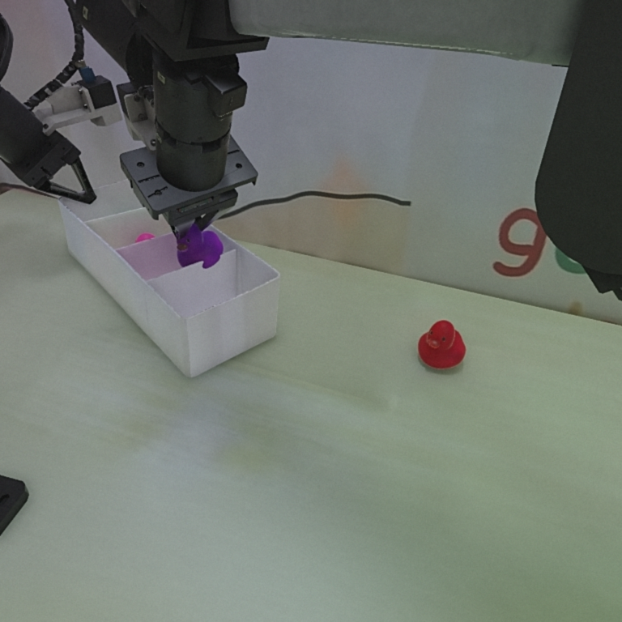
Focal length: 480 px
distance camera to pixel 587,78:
16.0 centimetres
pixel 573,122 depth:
16.8 centimetres
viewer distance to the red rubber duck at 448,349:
48.7 centimetres
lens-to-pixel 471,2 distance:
19.0 centimetres
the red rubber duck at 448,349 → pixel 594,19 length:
36.3 centimetres
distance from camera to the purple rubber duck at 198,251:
49.6 centimetres
